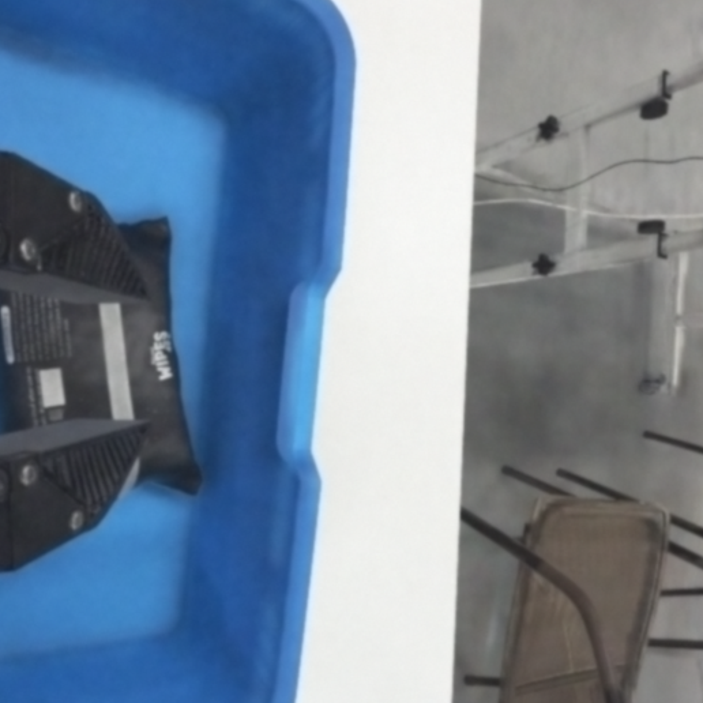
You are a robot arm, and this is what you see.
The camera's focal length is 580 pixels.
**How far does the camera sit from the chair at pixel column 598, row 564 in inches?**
About 41.8 inches.

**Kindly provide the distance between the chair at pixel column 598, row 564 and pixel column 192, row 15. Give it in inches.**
About 43.5 inches.

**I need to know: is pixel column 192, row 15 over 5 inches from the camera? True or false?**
True.

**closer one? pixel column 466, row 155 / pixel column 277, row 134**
Pixel column 277, row 134.

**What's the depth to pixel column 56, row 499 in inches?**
About 5.3 inches.

